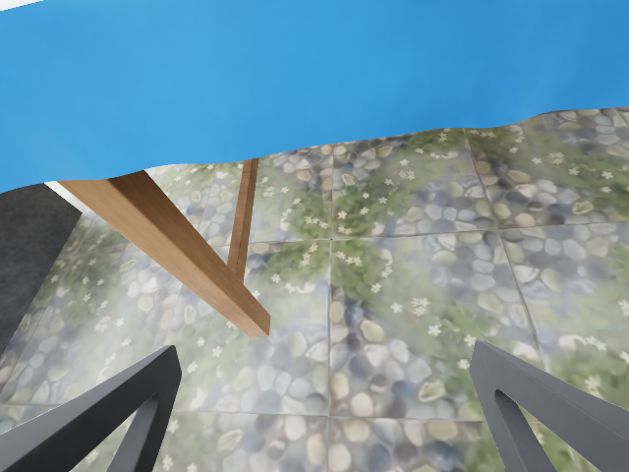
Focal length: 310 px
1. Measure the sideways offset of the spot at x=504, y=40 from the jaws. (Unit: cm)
right 7.2 cm
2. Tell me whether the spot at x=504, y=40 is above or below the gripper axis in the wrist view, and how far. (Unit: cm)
up 10.2 cm
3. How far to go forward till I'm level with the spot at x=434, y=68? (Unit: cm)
roughly 6.9 cm
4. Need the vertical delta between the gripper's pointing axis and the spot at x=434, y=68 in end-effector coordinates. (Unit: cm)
up 9.3 cm
